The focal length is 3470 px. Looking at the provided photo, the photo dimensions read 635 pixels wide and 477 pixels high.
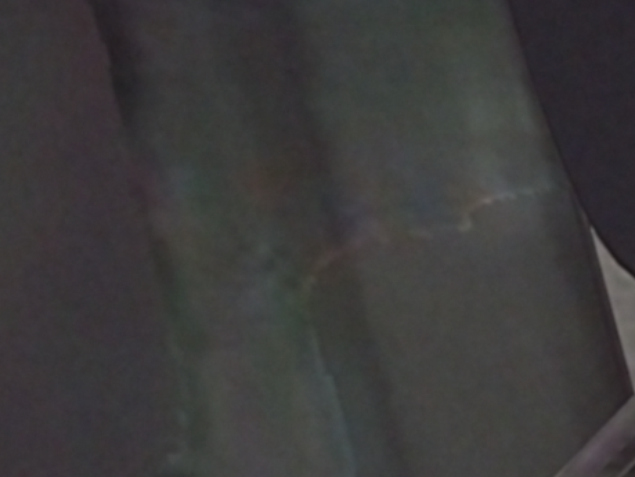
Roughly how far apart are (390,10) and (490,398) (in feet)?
0.81

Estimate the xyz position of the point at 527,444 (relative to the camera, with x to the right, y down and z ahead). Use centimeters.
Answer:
(10.1, 9.9, 167.1)

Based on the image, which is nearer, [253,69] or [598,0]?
[598,0]

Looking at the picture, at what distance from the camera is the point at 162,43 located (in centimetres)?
179.0

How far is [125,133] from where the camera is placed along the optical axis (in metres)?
1.75

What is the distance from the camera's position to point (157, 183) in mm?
1735

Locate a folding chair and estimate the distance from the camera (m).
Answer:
(274, 281), 1.708 m

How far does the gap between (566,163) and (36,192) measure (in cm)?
31.0

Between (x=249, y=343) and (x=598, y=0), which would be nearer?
(x=598, y=0)

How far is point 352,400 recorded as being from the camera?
167.2cm

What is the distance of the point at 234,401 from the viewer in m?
1.66

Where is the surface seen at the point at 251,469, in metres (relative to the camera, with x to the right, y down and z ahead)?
(-0.031, 0.109, 1.641)

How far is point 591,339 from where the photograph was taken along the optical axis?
5.648 feet

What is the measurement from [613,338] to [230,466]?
0.22m

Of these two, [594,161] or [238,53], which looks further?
[238,53]

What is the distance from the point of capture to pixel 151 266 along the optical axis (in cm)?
170.3

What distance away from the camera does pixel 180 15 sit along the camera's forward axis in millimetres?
1805

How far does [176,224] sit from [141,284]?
4.1 centimetres
